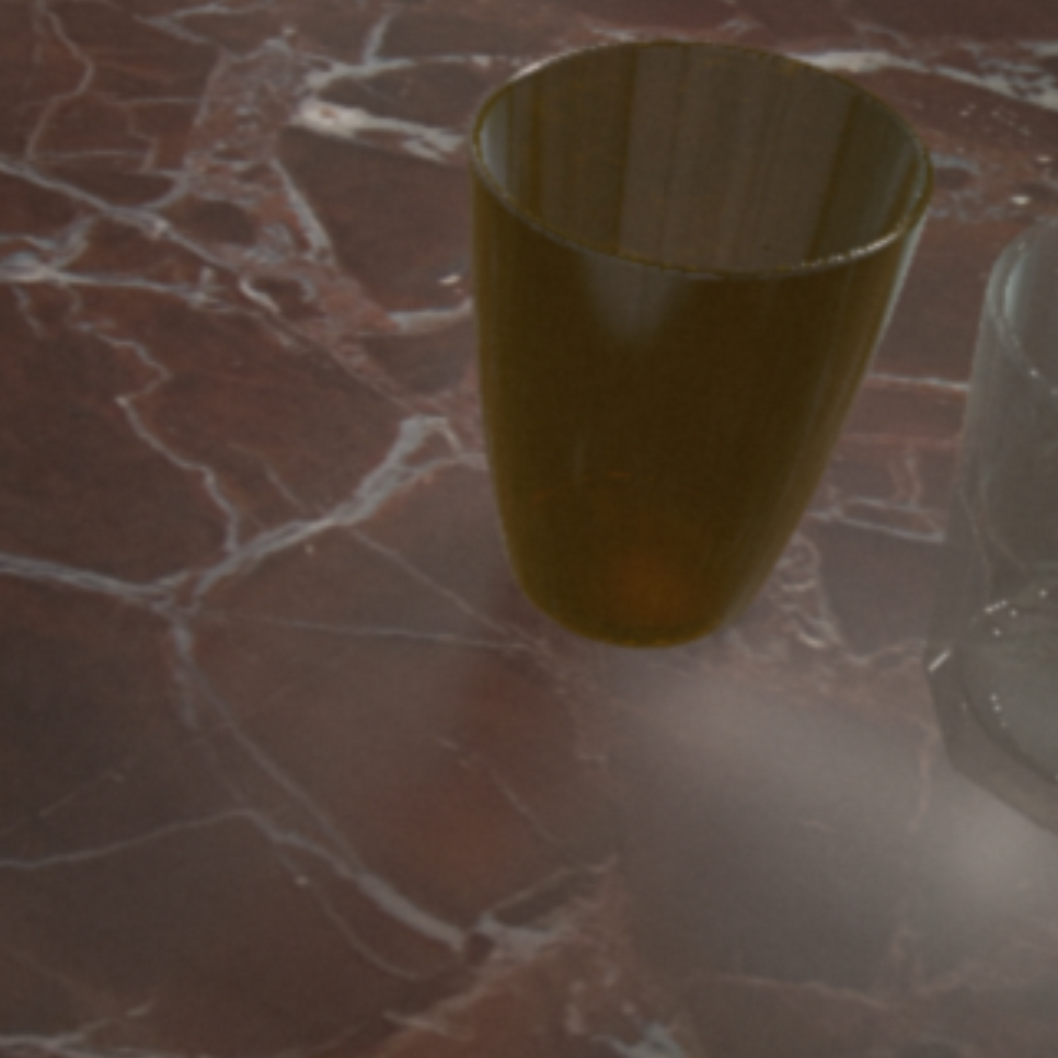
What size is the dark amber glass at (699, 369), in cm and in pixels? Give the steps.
Real size ≈ 11.1 cm
Edge pixels: (699, 43), (699, 640)
Apparent size = 640 - 43 = 597 px
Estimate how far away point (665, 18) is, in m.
0.539
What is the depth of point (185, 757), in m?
0.313
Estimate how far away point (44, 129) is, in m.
0.483
